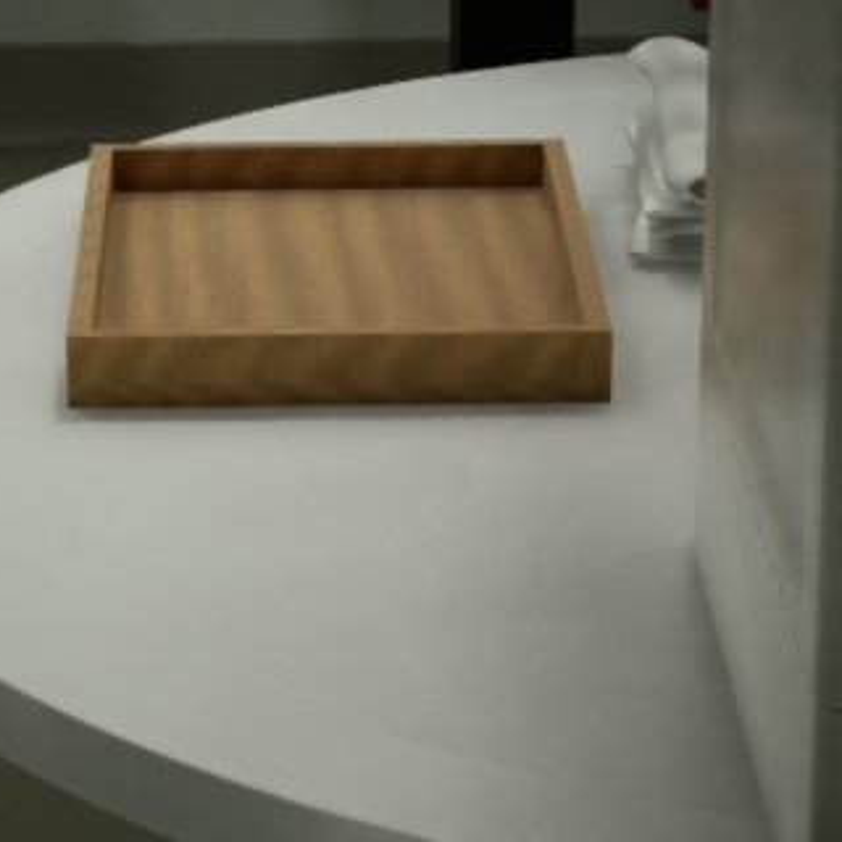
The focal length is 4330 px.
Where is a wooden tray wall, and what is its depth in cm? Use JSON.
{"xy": [167, 348], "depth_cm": 143.2}
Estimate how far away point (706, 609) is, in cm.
125.8
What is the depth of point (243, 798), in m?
1.148
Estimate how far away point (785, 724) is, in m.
1.082
